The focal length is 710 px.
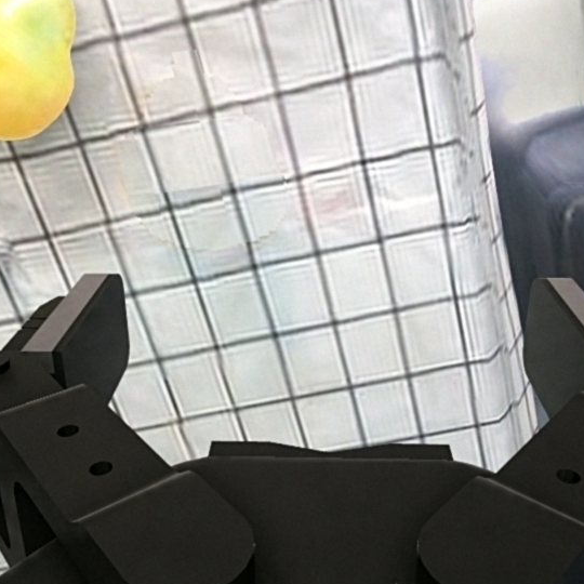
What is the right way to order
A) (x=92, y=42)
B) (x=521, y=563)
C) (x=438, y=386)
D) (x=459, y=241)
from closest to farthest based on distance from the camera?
(x=521, y=563) → (x=92, y=42) → (x=459, y=241) → (x=438, y=386)

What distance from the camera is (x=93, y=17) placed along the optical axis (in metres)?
0.373

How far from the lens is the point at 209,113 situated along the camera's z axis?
0.392 m

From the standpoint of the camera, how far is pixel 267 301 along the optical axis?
1.435 ft

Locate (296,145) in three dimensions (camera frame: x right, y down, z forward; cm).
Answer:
(0.3, -8.2, 39.8)

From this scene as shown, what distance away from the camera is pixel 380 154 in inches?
15.70

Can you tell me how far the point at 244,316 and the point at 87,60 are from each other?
17.2 cm

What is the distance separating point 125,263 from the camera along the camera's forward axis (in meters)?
0.429

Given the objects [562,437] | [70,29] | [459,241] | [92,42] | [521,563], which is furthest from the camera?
[459,241]

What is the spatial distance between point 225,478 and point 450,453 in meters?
0.029

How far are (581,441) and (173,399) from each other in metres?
0.406

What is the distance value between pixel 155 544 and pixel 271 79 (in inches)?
13.72

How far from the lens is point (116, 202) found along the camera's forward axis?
41.4cm

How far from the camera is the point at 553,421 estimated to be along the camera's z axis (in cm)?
8.5

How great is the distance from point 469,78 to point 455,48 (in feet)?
0.080

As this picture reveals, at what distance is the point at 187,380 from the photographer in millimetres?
461

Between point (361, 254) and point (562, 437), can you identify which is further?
point (361, 254)

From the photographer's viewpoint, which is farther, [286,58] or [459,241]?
[459,241]

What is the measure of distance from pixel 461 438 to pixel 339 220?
17.5 centimetres

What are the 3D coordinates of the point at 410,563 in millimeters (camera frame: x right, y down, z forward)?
(12, 28, 72)

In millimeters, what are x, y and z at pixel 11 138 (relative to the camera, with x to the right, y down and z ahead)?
(-138, -75, 350)

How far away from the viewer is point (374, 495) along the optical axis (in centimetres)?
8.2
